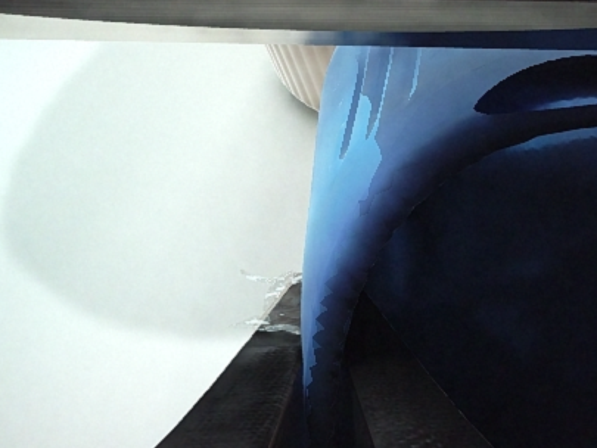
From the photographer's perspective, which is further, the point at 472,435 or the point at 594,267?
the point at 594,267

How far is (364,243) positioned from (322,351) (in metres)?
0.01

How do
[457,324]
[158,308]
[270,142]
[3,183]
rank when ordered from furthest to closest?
[3,183], [270,142], [158,308], [457,324]

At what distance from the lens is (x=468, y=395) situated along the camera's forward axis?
0.13 metres

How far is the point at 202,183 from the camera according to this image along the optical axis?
33.6 cm

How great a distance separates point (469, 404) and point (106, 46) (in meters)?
0.37

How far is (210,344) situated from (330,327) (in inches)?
7.31

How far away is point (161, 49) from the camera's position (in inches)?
16.91

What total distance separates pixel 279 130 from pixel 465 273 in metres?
0.21

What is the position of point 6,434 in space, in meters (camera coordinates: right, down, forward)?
(-0.103, 0.074, 0.269)

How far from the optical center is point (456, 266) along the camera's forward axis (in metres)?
0.15

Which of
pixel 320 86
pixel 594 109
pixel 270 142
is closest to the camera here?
pixel 594 109

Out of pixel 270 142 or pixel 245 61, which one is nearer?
pixel 270 142

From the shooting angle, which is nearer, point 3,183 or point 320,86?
point 320,86

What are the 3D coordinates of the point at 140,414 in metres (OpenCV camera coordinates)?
(-0.054, 0.065, 0.258)

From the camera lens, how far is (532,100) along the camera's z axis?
8.8 cm

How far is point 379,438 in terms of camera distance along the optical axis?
8.2 cm

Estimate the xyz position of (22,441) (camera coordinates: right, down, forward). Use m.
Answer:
(-0.096, 0.076, 0.265)

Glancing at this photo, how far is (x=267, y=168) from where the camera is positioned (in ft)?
1.08

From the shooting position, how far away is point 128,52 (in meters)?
0.44

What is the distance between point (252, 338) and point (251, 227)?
20.3 centimetres

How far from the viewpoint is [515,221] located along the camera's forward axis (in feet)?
0.52

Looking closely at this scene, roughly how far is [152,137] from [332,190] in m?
0.28
